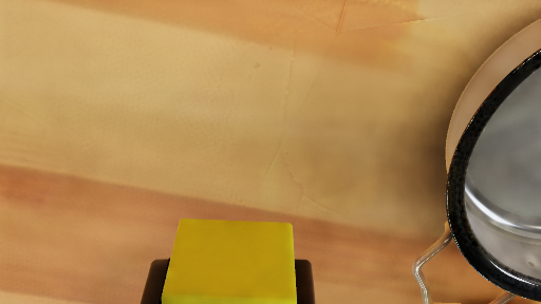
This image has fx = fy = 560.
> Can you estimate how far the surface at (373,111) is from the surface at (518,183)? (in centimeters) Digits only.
5.8
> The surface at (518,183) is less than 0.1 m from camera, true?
No.
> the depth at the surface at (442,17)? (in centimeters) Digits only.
16.5
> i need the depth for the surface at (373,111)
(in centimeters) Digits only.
18.1
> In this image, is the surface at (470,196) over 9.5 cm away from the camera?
Yes.
